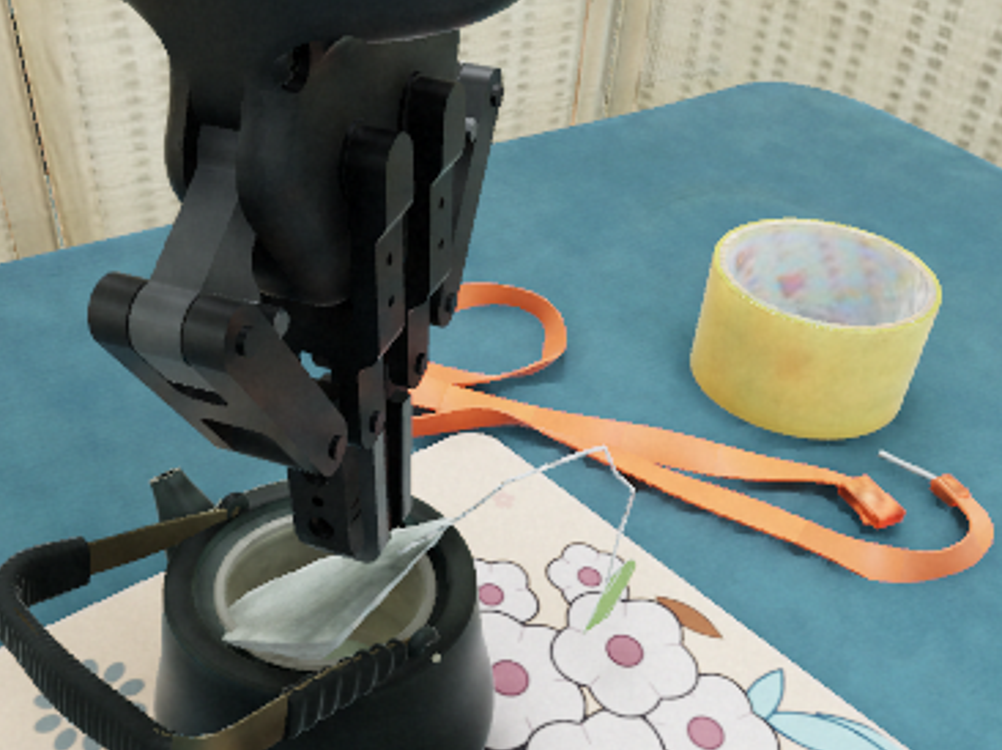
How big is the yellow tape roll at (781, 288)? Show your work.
Actual size: about 8.6 cm
Opposite edges: (703, 302), (919, 356)
Apparent size = sqrt((919 - 703)^2 + (356 - 302)^2) = 223 px
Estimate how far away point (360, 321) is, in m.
0.212
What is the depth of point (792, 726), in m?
0.336
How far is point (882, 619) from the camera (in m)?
0.377
